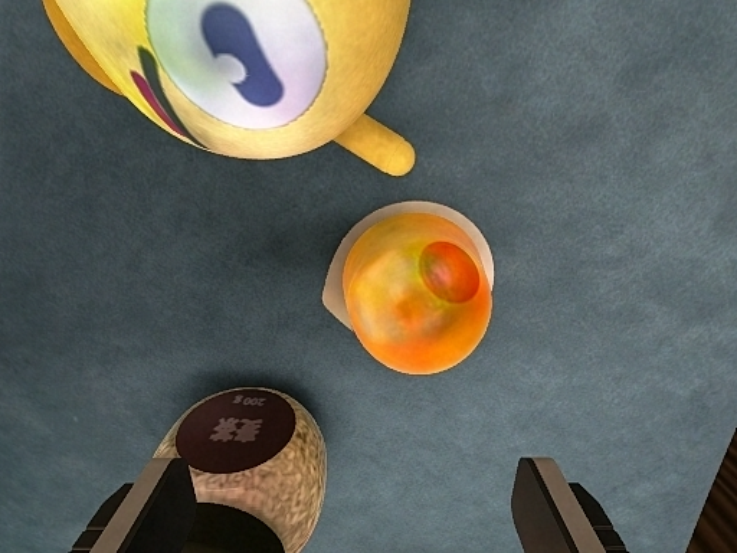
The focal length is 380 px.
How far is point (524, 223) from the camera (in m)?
0.199
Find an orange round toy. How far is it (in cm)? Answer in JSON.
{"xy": [415, 265], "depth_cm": 15.6}
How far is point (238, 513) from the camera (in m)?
0.162
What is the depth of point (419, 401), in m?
0.241
